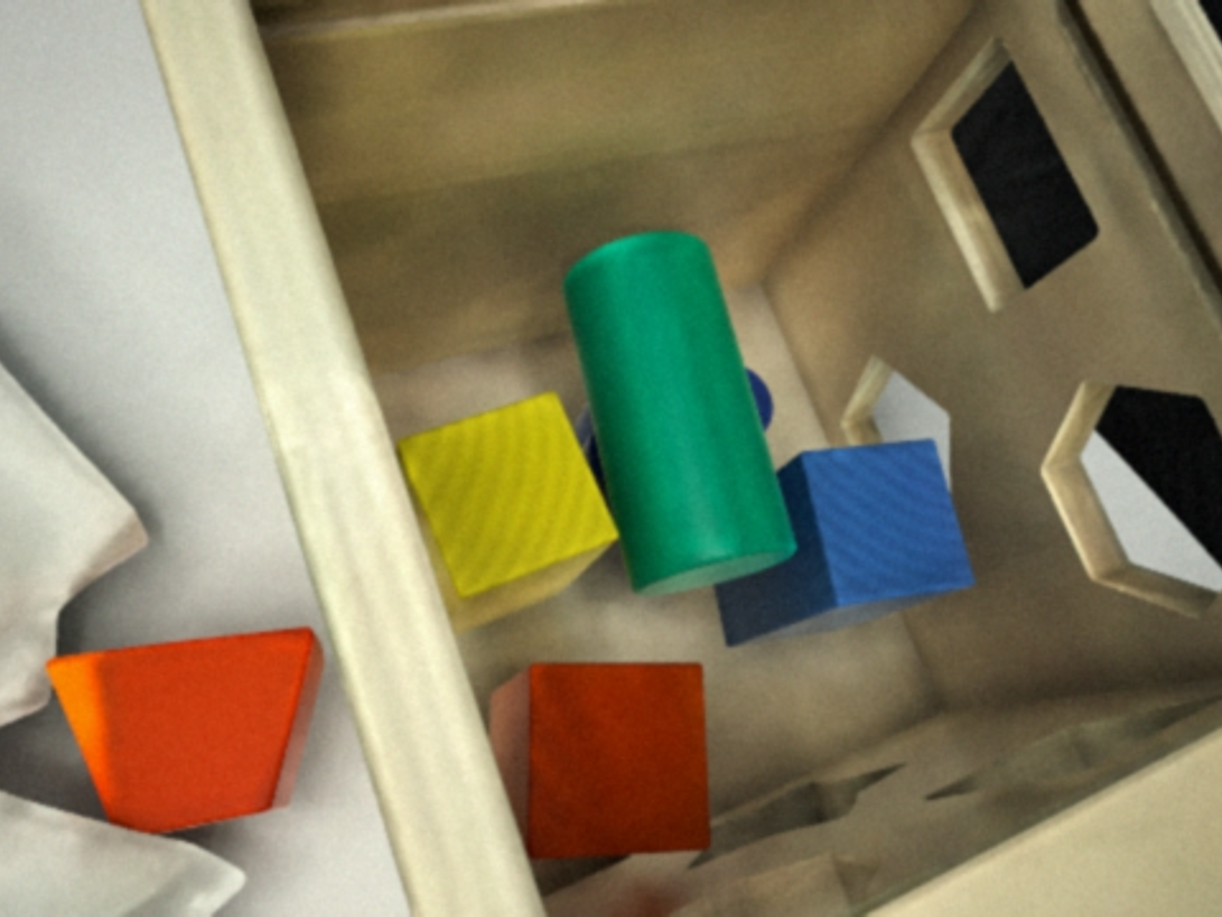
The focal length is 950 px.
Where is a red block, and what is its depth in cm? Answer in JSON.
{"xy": [123, 717], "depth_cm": 16.4}
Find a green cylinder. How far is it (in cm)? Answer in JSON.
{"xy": [696, 513], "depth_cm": 15.9}
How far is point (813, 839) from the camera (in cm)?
15.6
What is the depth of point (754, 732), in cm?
22.0
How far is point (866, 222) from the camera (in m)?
0.21
